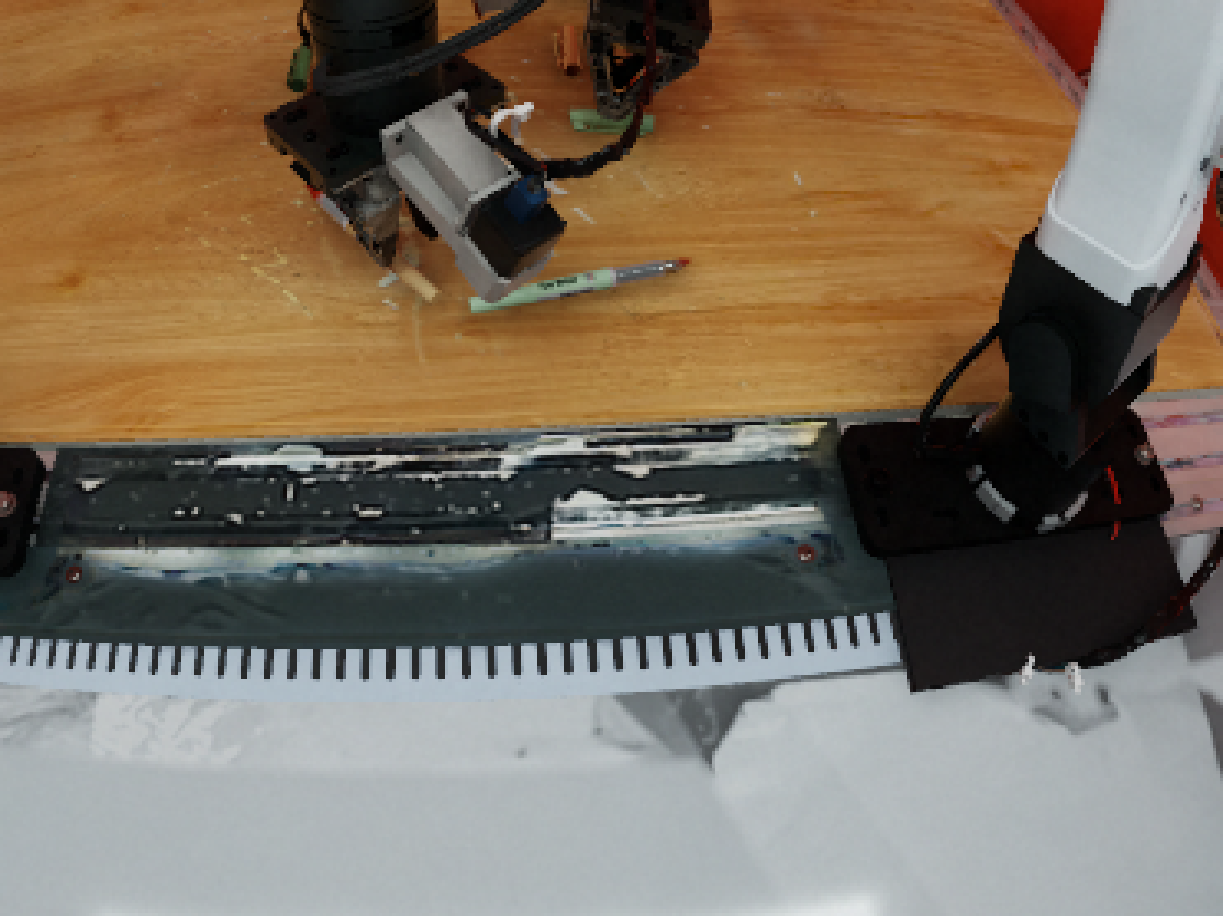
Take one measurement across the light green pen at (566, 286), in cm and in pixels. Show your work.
Actual size ≈ 12.6 cm
Edge pixels: (468, 305), (688, 263)
Size in pixels = √((688 − 468)² + (305 − 263)²) = 224 px
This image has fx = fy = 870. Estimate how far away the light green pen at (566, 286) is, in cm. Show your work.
Depth = focal length × actual size / size in pixels = 870 × 12.6 / 224 = 48.9 cm
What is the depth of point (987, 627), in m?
0.352
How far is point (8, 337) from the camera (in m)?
0.471
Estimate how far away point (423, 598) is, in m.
0.376
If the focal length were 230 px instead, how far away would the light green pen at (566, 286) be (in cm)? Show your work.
Depth = focal length × actual size / size in pixels = 230 × 12.6 / 224 = 12.9 cm
